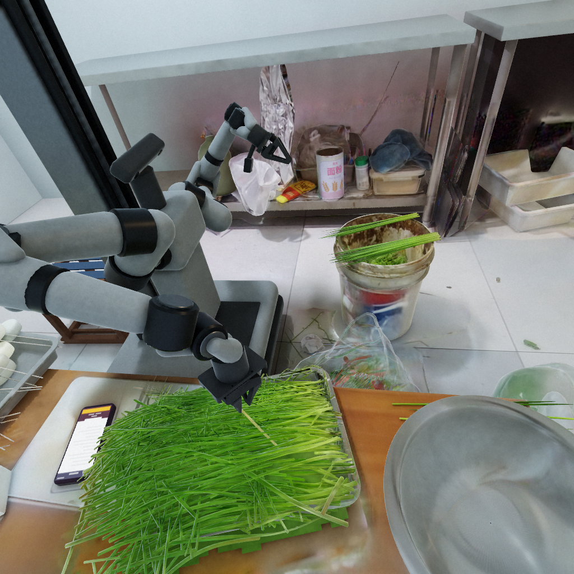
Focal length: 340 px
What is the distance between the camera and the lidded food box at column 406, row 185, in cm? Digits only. 158
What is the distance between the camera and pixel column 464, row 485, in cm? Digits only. 59
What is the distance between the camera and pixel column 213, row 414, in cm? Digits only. 65
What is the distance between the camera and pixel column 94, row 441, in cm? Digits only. 71
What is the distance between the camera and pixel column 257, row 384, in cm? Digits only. 57
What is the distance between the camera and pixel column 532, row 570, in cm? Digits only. 50
